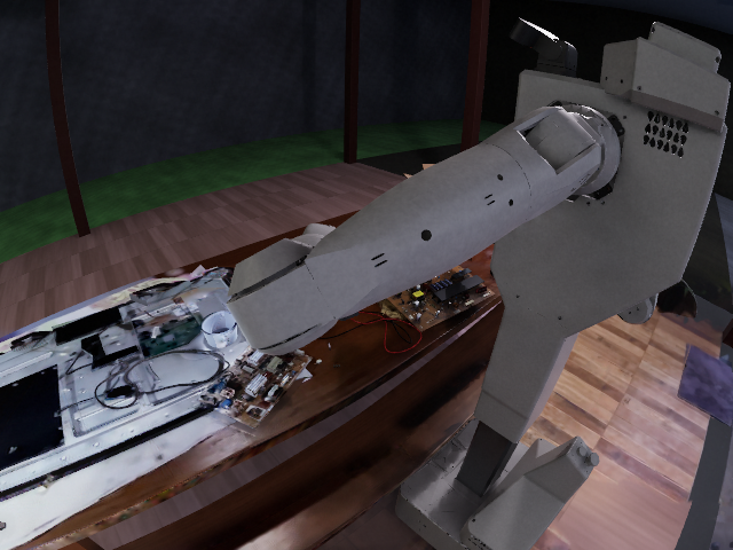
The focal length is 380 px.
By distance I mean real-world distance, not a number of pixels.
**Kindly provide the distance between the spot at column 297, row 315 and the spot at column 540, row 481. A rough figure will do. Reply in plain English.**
The distance of the spot at column 297, row 315 from the spot at column 540, row 481 is about 0.99 meters.

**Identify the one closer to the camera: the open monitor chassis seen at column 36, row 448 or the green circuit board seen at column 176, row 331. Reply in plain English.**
For the open monitor chassis seen at column 36, row 448 versus the green circuit board seen at column 176, row 331, closer to the camera is the open monitor chassis.

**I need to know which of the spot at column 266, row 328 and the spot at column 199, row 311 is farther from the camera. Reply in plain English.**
Between the spot at column 266, row 328 and the spot at column 199, row 311, the object deeper in the scene is the spot at column 199, row 311.

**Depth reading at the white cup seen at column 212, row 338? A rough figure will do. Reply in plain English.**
Seen from the camera, the white cup seen at column 212, row 338 lies at a depth of 0.89 meters.

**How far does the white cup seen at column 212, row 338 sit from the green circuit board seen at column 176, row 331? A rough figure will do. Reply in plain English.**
As the crow flies, the green circuit board seen at column 176, row 331 to the white cup seen at column 212, row 338 is 0.15 meters.

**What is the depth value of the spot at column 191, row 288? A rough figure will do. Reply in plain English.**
The depth at the spot at column 191, row 288 is 1.15 meters.

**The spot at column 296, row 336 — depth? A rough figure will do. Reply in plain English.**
As far as I can tell, the spot at column 296, row 336 is 0.36 meters from the camera.

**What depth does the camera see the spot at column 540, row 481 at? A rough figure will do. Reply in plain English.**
From the lens, the spot at column 540, row 481 is about 0.93 meters away.

